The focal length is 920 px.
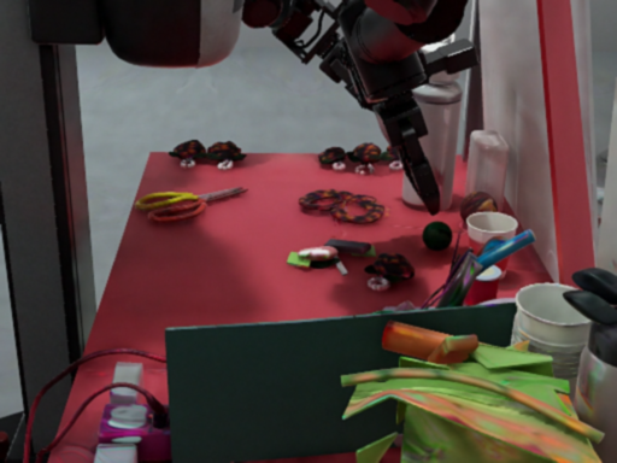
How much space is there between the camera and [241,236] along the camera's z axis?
55.69 inches

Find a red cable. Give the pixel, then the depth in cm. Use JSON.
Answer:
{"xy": [97, 353], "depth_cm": 107.6}

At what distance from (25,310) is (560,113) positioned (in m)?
0.81

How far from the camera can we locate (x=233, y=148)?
1.70 metres

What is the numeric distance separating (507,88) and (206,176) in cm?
54.1

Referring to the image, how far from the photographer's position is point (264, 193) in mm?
1575

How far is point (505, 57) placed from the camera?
148.5cm

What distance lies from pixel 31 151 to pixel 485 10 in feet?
2.63

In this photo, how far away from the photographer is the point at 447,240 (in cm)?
136.7

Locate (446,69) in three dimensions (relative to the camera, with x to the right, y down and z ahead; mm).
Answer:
(189, -222, 1262)

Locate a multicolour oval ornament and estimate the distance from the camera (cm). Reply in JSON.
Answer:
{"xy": [223, 148], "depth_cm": 169.1}

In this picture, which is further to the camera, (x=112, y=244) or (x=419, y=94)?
(x=112, y=244)

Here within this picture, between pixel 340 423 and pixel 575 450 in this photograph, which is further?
pixel 340 423

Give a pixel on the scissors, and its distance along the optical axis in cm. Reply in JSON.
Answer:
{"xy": [182, 217], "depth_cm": 145.0}

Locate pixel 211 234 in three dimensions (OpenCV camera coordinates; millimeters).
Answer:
(-149, 5, 1420)

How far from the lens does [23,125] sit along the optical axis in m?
1.21

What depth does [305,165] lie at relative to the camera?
170.1cm

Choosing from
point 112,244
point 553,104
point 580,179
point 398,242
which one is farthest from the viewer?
point 112,244

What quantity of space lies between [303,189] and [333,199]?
0.213 ft

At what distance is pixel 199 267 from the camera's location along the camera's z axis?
4.328 feet

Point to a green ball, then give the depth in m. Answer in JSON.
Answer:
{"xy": [435, 235], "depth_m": 1.362}
